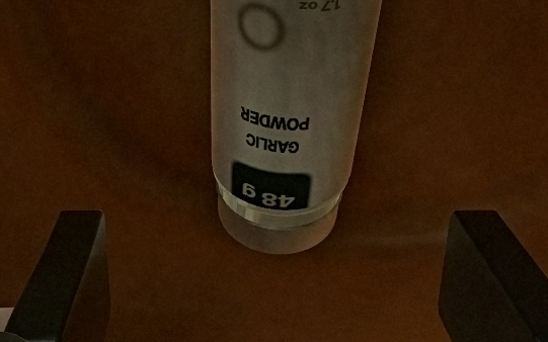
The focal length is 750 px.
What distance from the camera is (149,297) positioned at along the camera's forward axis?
23.7cm

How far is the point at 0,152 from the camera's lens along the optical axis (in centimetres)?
20.6

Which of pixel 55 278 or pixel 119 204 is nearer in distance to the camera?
pixel 55 278

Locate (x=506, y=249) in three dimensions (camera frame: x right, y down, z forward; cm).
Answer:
(3.4, 1.2, 11.3)

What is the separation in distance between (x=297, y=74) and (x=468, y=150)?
94 mm

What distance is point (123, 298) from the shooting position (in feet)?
0.753

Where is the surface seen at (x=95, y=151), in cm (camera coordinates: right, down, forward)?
(-6.0, -0.7, 25.1)

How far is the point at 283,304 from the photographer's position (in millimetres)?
260

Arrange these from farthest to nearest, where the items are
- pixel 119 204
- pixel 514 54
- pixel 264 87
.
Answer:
1. pixel 119 204
2. pixel 514 54
3. pixel 264 87

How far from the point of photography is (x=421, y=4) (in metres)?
0.218

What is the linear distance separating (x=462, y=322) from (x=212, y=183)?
161 mm

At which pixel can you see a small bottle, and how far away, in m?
(276, 8), 0.173 m

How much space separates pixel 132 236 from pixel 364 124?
0.085m

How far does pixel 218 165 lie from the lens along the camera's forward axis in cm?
22.1

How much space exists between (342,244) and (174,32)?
4.09 inches

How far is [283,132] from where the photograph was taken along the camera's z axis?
0.648 feet

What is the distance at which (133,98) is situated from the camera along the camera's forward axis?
0.806 ft
